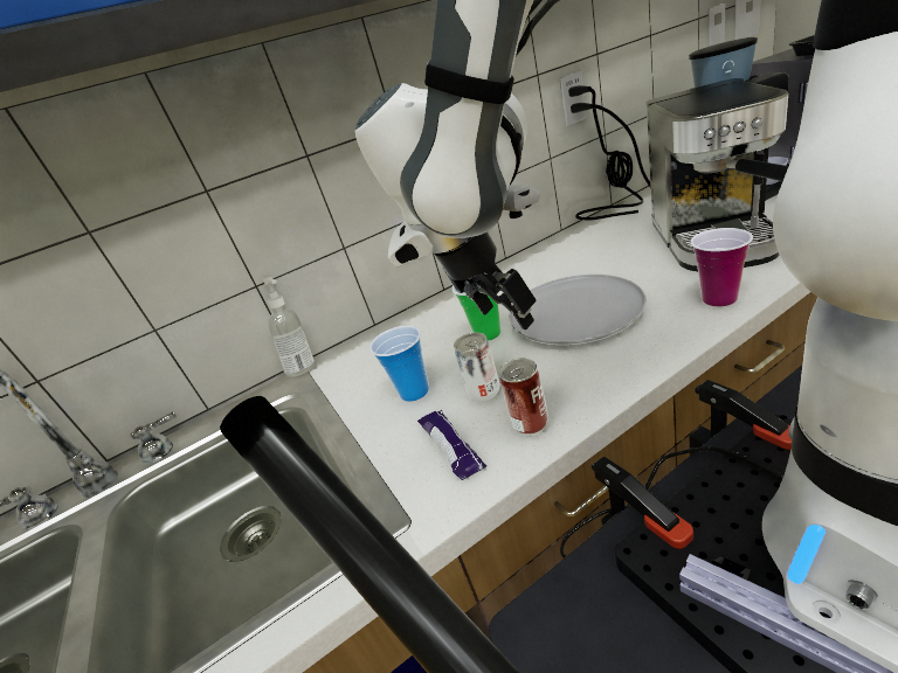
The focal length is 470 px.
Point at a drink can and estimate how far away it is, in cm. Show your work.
Position in the image: (532, 408)
Edge pixels: (515, 358), (531, 434)
Size in pixels = √((531 − 515)² + (434 − 358)²) = 78 px
Real size ≈ 11.1 cm
Depth = focal length × real size ÷ size in pixels = 470 × 11.1 ÷ 78 = 66.9 cm
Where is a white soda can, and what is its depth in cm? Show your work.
Position in the image: (474, 370)
Edge pixels: (467, 334), (487, 400)
Size in pixels = √((487 − 467)² + (400 − 334)²) = 69 px
Real size ≈ 11.3 cm
Depth = focal length × real size ÷ size in pixels = 470 × 11.3 ÷ 69 = 77.0 cm
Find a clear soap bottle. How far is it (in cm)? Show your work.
Position in the image: (295, 360)
Edge pixels: (277, 307), (302, 374)
Size in pixels = √((302 − 277)² + (374 − 307)²) = 72 px
Real size ≈ 15.2 cm
Depth = focal length × real size ÷ size in pixels = 470 × 15.2 ÷ 72 = 99.2 cm
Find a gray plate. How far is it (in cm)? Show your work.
Position in the image: (585, 317)
Edge pixels: (509, 319), (646, 299)
Size in pixels = √((646 − 509)² + (319 − 299)²) = 138 px
Real size ≈ 26.3 cm
Depth = focal length × real size ÷ size in pixels = 470 × 26.3 ÷ 138 = 89.6 cm
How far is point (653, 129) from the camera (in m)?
1.035
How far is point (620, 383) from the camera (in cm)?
72.9
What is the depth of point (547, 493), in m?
0.702
